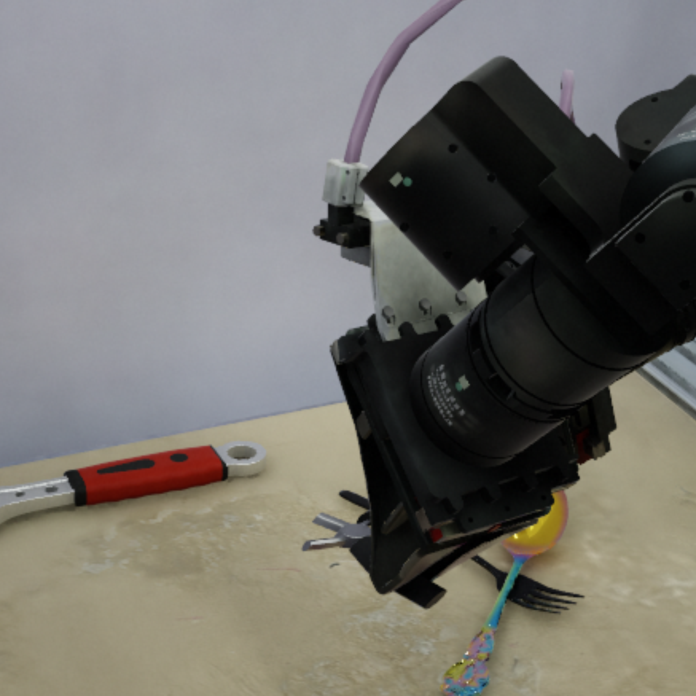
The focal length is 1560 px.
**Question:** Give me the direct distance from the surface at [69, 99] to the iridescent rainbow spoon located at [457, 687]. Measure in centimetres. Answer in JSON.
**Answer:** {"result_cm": 47.7}

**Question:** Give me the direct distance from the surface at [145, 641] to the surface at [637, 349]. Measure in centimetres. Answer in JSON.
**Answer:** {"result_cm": 43.3}

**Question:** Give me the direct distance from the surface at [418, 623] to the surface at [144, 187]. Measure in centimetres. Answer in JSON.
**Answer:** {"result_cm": 37.9}

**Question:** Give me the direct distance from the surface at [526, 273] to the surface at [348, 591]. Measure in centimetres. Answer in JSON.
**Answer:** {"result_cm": 40.5}

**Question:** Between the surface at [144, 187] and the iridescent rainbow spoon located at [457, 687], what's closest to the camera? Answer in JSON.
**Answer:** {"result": "iridescent rainbow spoon located at [457, 687]"}

